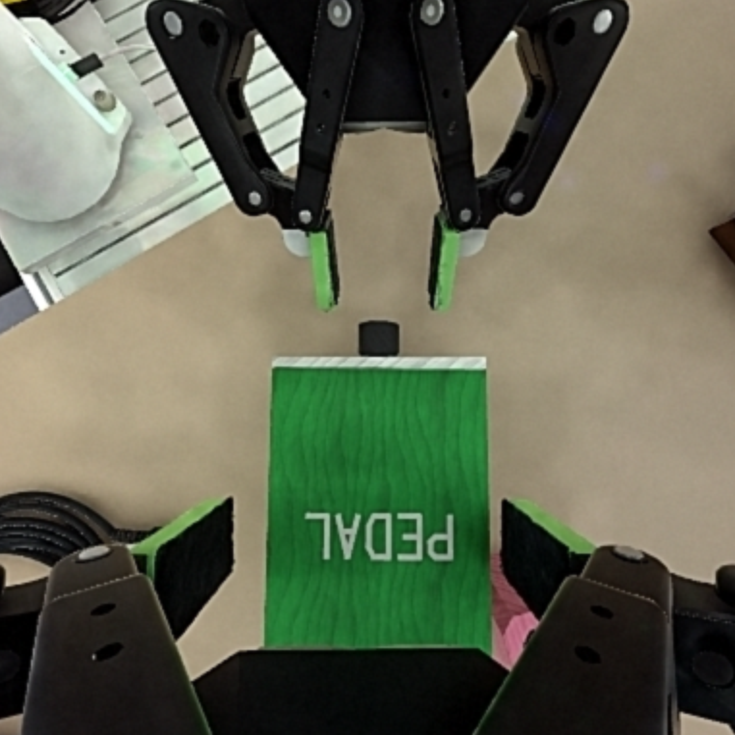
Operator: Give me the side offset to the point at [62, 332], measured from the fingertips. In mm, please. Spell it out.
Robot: left: two hundred two millimetres
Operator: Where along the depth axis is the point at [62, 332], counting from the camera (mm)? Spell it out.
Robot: two hundred seventeen millimetres
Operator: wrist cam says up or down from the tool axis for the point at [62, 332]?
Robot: up
